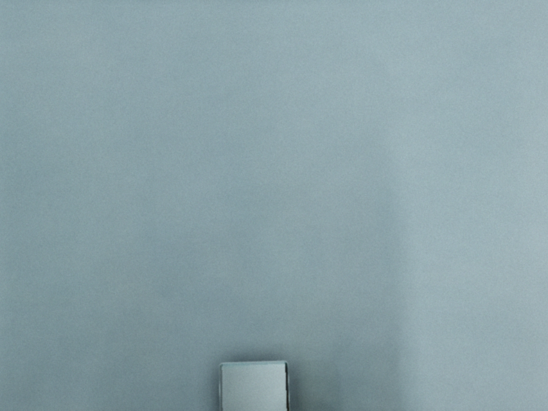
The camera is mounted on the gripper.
- How far away from the viewer does the point at x=256, y=371 sit? No need to be exact.
- Approximately 0.09 m.
- What depth would a depth sensor at the camera report for the point at x=274, y=401? No need to be exact.
- I'd estimate 0.09 m.
- 0.21 m: is the point at x=263, y=390 farther than that from the camera?
- nope
- Can you tell how far the point at x=237, y=403 is from the camera? No need to be exact.
- 0.09 m or so.
- Could you estimate how far the point at x=257, y=401 is from the camera? No need to be exact.
- Roughly 0.09 m.
